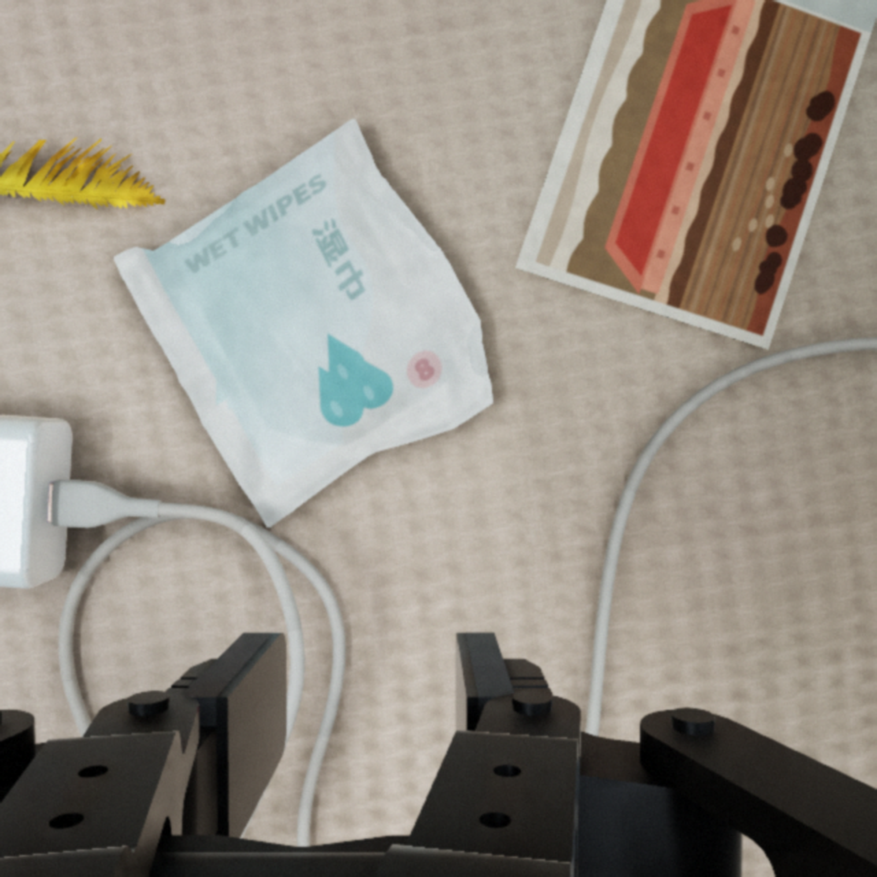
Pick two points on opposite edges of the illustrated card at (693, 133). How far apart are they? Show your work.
Actual span ~ 8.6 cm
Endpoints: (574, 95), (824, 176)
Apparent span = sqrt((824 - 574)**2 + (176 - 95)**2) = 263 px
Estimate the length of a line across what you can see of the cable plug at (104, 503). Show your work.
Actual span ~ 3.4 cm
Endpoints: (48, 503), (158, 503)
Apparent span = 158 - 48 = 110 px
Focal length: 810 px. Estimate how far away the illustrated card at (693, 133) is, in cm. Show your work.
Distance from the camera = focal length * actual span / apparent span = 810 * 8.6 / 263 = 26.5 cm
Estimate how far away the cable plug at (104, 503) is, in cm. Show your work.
Distance from the camera = focal length * actual span / apparent span = 810 * 3.4 / 110 = 25.0 cm
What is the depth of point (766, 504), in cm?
27.0
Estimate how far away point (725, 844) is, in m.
0.090
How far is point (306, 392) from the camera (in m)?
0.250
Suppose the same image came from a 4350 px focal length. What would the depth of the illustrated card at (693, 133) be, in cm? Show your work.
Distance from the camera = focal length * actual span / apparent span = 4350 * 8.6 / 263 = 142.2 cm
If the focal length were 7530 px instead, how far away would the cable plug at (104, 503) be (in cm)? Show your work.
Distance from the camera = focal length * actual span / apparent span = 7530 * 3.4 / 110 = 232.7 cm
